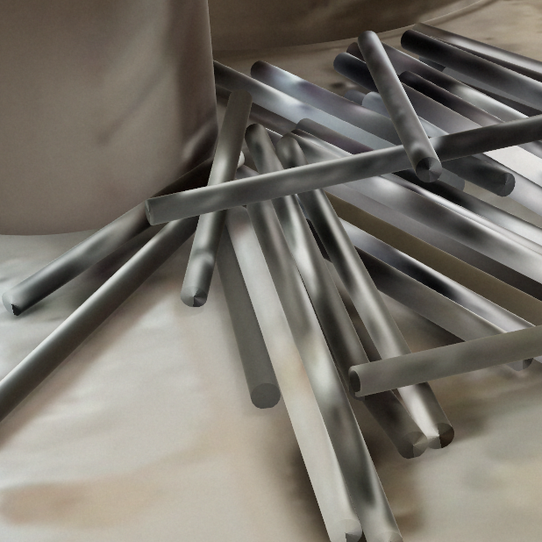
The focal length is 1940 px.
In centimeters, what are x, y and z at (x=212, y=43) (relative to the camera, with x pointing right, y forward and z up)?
(-3.2, 108.0, 12.6)

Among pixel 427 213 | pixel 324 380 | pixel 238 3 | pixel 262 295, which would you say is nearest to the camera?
pixel 324 380

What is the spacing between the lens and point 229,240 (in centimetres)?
84.0

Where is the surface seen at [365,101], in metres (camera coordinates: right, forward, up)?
(0.047, 0.960, 0.084)

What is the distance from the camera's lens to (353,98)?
982 mm

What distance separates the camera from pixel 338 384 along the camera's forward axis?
71.5 cm

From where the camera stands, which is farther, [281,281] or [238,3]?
[238,3]

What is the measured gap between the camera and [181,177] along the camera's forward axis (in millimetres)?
883

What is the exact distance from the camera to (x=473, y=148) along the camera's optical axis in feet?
2.86

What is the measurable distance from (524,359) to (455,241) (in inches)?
4.40

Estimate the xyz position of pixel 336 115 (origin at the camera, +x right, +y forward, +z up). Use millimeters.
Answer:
(32, 967, 77)

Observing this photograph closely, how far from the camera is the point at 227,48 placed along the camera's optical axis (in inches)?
42.57

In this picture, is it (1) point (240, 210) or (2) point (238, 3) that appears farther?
(2) point (238, 3)

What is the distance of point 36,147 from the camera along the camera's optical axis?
0.86m

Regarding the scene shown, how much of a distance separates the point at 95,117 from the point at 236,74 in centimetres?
17.5

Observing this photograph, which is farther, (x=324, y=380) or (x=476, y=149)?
(x=476, y=149)

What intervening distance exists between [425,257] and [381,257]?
0.02 meters

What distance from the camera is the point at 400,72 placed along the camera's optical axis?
995mm

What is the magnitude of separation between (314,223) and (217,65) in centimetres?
22.2

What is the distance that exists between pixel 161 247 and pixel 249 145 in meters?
0.10

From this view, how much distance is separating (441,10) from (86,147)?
317 mm

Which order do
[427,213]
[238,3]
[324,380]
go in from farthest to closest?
[238,3], [427,213], [324,380]

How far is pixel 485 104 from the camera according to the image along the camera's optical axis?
36.81 inches
